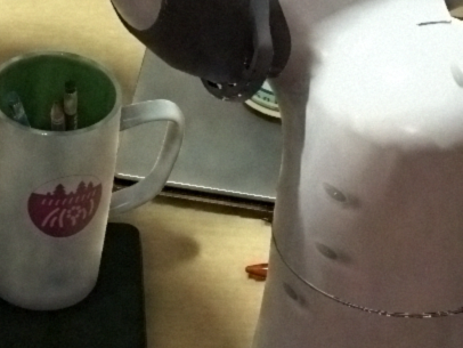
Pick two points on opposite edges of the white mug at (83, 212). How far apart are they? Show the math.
Actual size: about 15.8 cm
Opposite edges: (83, 57), (83, 298)
Apparent size = 298 - 57 = 241 px
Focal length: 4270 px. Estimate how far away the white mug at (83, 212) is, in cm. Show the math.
Depth = focal length * actual size / apparent size = 4270 * 15.8 / 241 = 279.9 cm
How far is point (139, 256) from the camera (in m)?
2.763
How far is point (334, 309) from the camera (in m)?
1.851
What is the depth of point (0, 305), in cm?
272.3
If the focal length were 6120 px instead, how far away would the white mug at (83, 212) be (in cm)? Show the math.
Depth = focal length * actual size / apparent size = 6120 * 15.8 / 241 = 401.2 cm
